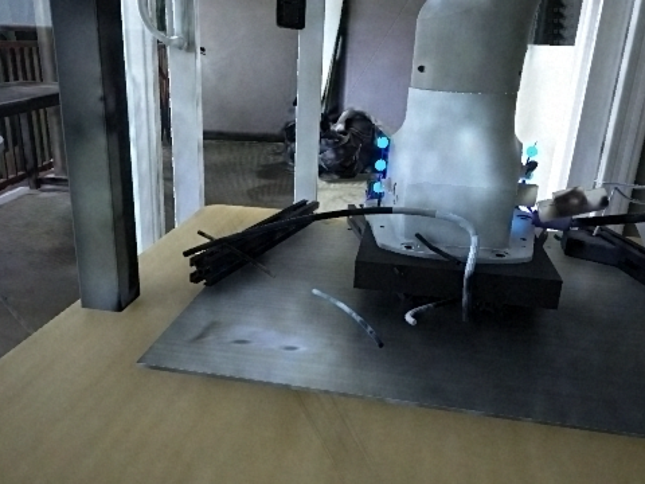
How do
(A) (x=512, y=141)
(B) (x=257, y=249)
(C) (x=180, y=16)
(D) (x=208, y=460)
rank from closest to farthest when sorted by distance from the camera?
(D) (x=208, y=460) < (A) (x=512, y=141) < (B) (x=257, y=249) < (C) (x=180, y=16)

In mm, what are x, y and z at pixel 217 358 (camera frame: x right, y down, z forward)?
(-80, 89, 436)

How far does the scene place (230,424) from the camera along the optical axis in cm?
36.9

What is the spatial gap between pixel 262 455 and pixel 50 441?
130mm

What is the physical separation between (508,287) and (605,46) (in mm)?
783

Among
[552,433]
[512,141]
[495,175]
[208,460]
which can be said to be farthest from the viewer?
[512,141]

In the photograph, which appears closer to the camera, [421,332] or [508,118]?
[421,332]

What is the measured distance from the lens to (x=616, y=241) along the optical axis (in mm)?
664

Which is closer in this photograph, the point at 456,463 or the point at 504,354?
the point at 456,463

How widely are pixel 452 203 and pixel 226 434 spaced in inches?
11.38

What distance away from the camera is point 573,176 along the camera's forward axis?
115.2cm

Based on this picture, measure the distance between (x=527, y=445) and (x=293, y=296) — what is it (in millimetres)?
251

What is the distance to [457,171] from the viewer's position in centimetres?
53.6

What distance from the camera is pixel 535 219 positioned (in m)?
0.609

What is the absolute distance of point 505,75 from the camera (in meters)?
0.564

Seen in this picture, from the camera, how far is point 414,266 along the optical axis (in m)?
0.501

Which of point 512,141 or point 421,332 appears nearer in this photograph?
point 421,332

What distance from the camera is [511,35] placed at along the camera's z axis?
551mm

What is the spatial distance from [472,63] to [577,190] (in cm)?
15.5

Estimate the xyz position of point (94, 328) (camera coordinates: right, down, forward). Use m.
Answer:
(-0.193, 0.073, 0.479)

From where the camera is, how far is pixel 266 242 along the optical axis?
2.169 ft

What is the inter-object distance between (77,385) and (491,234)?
0.366m

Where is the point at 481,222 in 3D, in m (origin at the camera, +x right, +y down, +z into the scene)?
(0.143, -0.017, 0.526)
